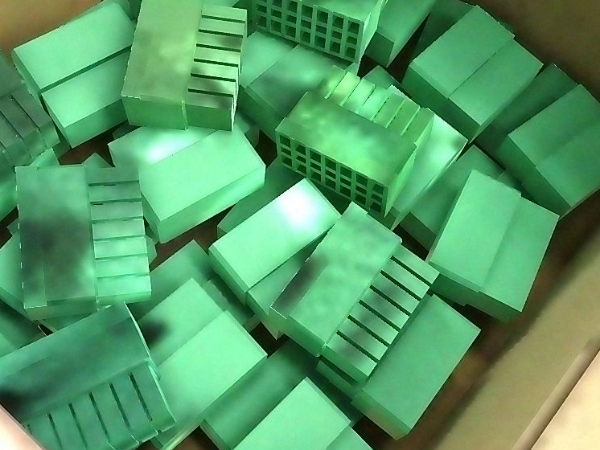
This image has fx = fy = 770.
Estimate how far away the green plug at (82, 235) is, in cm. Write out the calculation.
Actual span: about 2.7 cm
Endpoints: (77, 163), (88, 312)
Apparent span = sqrt((88 - 77)^2 + (312 - 163)^2) = 149 px
Depth = focal length * actual span / apparent span = 770 * 2.7 / 149 = 14.0 cm
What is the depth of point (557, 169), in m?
0.166
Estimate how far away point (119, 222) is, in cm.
13.8
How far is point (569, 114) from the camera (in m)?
0.173
